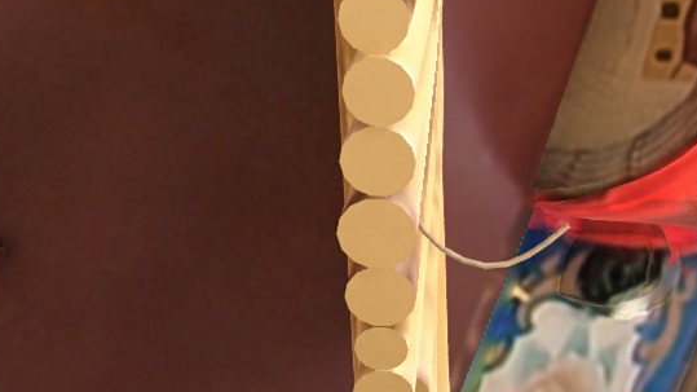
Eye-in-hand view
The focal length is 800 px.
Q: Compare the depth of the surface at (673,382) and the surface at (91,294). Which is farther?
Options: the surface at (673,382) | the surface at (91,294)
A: the surface at (673,382)
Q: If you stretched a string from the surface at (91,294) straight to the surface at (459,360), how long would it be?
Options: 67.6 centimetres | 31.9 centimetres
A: 31.9 centimetres
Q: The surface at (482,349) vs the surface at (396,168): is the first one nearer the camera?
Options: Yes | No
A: No
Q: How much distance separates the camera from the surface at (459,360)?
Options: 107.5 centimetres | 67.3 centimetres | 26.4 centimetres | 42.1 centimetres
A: 67.3 centimetres
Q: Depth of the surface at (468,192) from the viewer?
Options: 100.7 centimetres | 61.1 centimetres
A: 61.1 centimetres
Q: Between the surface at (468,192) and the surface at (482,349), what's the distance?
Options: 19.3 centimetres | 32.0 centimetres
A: 19.3 centimetres
